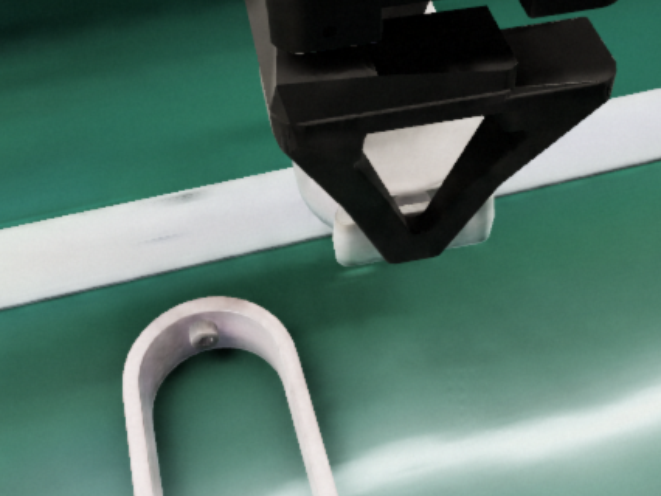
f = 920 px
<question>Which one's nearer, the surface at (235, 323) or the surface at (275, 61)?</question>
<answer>The surface at (275, 61)</answer>
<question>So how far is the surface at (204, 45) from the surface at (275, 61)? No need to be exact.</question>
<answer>28 cm</answer>
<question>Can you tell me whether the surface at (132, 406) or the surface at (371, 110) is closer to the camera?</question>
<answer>The surface at (371, 110)</answer>
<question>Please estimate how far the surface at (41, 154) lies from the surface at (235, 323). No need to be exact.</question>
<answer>15 cm</answer>
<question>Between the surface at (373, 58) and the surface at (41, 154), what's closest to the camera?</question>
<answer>The surface at (373, 58)</answer>
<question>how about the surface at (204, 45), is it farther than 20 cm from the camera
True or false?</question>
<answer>True</answer>
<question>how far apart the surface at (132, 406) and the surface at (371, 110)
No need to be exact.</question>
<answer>14 cm</answer>
